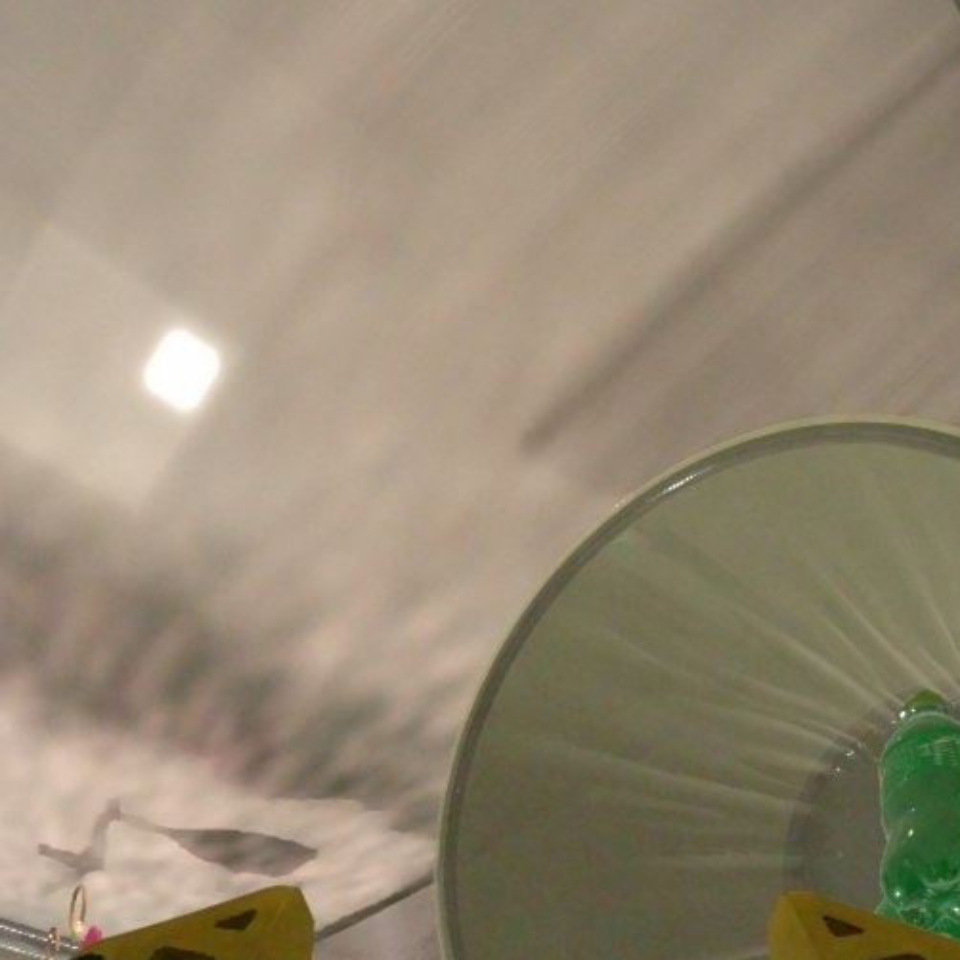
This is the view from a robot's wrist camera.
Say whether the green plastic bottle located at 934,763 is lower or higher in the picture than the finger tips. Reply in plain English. The green plastic bottle located at 934,763 is higher in the picture.
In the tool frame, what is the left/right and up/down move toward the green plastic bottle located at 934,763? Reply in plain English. The alignment correction needed for the green plastic bottle located at 934,763 in the end effector's frame is 198 millimeters to the right and 164 millimeters down.
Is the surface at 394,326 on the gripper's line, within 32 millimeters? no
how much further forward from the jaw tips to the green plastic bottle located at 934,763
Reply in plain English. The fingertips would draw even with the green plastic bottle located at 934,763 after a forward move of 160 millimeters.
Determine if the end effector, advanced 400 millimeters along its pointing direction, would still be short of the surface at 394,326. no
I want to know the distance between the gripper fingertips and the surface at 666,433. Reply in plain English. From the fingertips, the distance to the surface at 666,433 comes to 292 millimeters.
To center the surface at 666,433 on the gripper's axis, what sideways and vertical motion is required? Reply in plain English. To center the surface at 666,433 on the tool axis, the gripper moves 61 millimeters to the right and 35 millimeters down.
